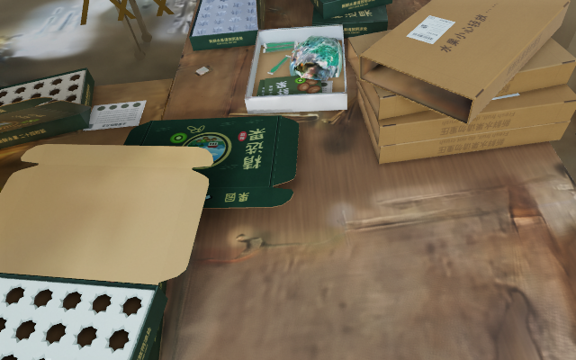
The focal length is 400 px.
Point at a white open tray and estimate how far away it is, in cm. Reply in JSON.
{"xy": [319, 102], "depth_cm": 135.8}
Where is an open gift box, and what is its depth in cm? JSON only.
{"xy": [58, 115], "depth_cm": 133.2}
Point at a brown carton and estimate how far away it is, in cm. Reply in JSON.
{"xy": [555, 58], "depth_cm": 107.1}
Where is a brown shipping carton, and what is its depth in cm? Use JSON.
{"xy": [488, 46], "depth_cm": 100.9}
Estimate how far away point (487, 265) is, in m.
0.955
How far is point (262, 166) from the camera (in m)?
1.137
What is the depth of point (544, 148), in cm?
117.0
